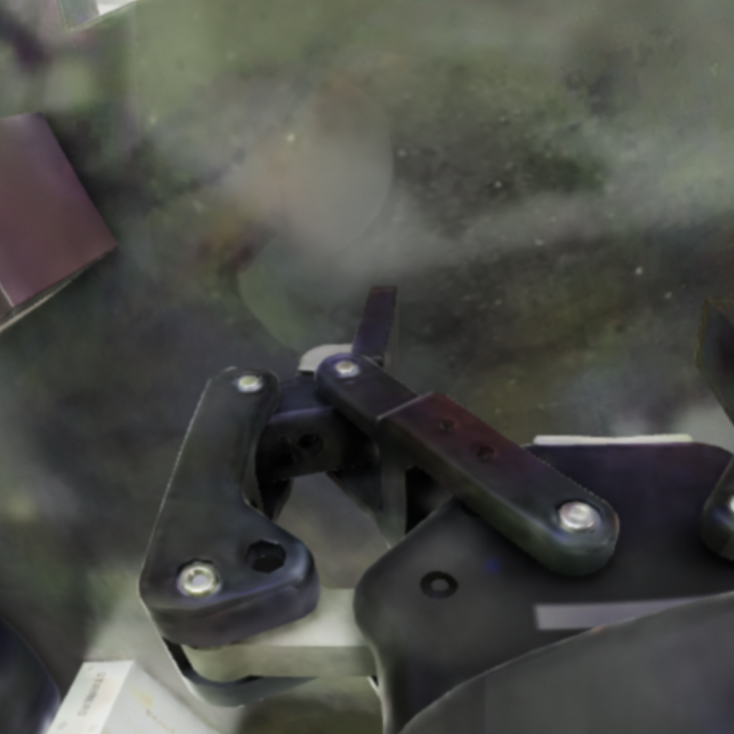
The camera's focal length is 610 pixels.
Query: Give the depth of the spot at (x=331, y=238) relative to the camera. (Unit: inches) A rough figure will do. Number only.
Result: 11
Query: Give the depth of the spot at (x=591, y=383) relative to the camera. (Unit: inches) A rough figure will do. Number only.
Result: 11
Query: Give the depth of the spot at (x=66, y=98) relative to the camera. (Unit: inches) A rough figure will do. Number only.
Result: 10
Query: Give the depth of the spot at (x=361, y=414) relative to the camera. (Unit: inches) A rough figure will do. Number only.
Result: 4
